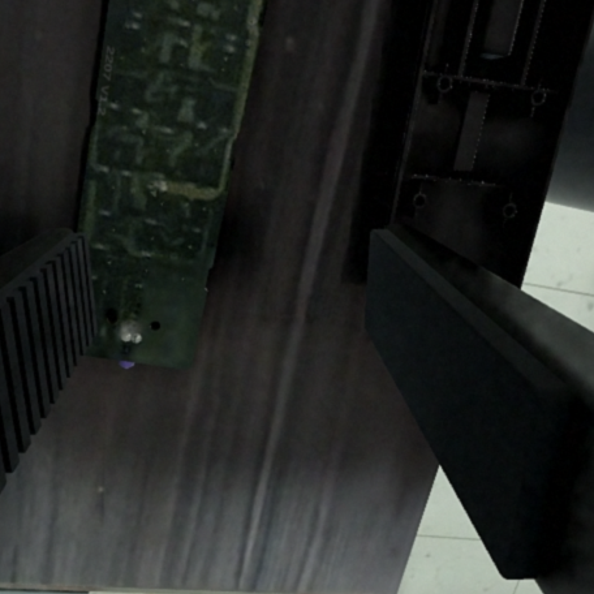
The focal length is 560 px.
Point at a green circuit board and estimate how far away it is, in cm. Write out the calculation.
Pixel: (211, 26)
Endpoints: (101, 57), (249, 88)
Apparent span = sqrt((249 - 101)**2 + (88 - 57)**2) = 151 px
Real span ~ 3.7 cm
Distance from the camera = focal length * real span / apparent span = 560 * 3.7 / 151 = 13.7 cm
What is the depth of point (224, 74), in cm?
14.1
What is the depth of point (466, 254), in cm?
16.9
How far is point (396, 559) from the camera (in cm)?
20.7
